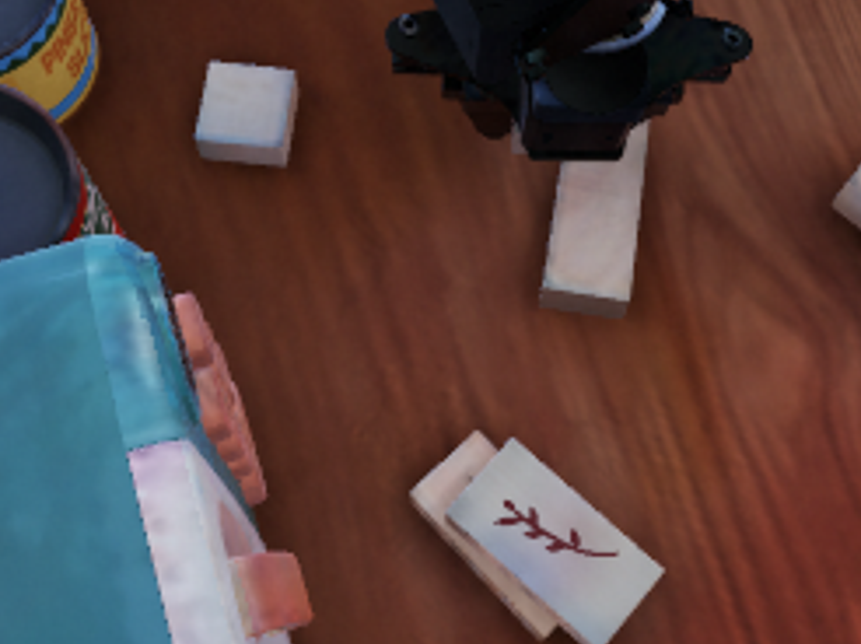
(1) How much length does the white rectangular block at (x=505, y=519) have? Round it.
Solution: 6 centimeters
(2) Set the gripper width for the white square block at (x=246, y=124): how wide is it? Round it.
Solution: 3 centimeters
(3) How wide is the white rectangular block at (x=505, y=519), so I know how far to open the claw? Round it.
Solution: 3 centimeters
(4) What's the range from the camera to the white rectangular block at (x=505, y=519)? Round it.
Solution: 41 centimeters
